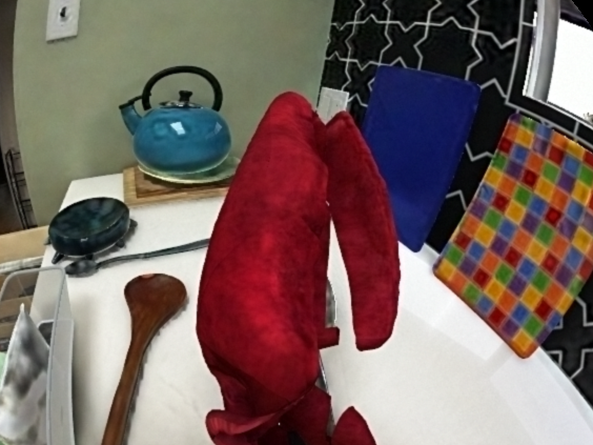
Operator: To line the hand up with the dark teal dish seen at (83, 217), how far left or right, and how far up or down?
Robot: 28.0 cm left; 9.2 cm up
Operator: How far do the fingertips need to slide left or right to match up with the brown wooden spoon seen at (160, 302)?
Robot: 11.6 cm left
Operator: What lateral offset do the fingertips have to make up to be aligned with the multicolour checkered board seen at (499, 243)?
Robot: 34.7 cm right
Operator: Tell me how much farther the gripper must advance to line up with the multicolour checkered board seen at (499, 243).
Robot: Around 20.7 cm
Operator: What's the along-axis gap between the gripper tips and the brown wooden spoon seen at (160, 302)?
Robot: Around 18.0 cm
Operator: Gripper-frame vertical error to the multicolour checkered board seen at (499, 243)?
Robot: 6.0 cm up
